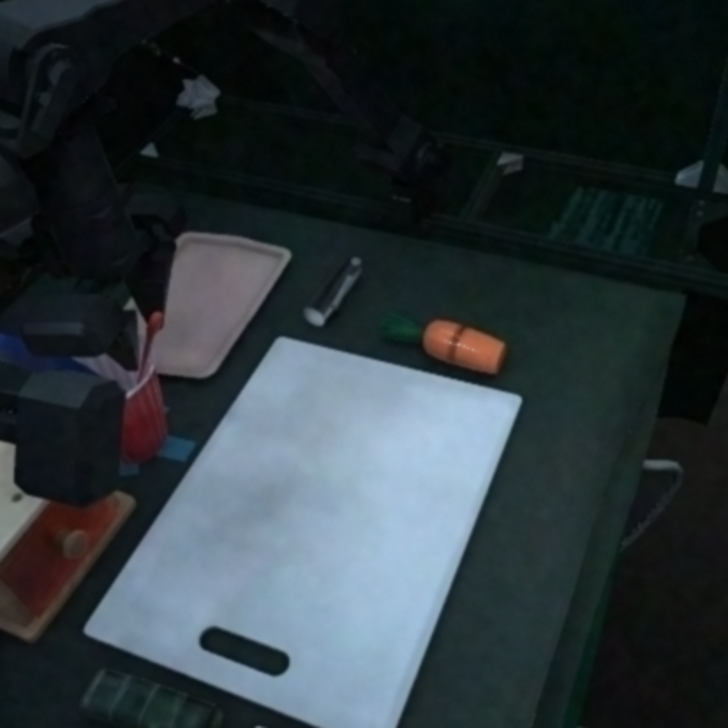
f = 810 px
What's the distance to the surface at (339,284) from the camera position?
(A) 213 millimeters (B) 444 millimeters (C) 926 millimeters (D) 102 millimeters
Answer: C
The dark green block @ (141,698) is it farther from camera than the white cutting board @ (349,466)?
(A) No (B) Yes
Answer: A
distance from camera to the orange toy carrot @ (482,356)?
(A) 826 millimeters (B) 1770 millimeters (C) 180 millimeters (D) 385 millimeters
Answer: A
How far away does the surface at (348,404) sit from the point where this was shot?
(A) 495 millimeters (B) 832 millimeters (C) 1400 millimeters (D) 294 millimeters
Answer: B
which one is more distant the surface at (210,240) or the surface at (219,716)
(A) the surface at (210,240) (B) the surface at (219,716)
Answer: A
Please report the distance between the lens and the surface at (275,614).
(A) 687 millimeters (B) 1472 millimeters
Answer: A
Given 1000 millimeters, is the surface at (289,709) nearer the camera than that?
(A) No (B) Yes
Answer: B
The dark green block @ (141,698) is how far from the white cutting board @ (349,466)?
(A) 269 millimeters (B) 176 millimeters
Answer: A
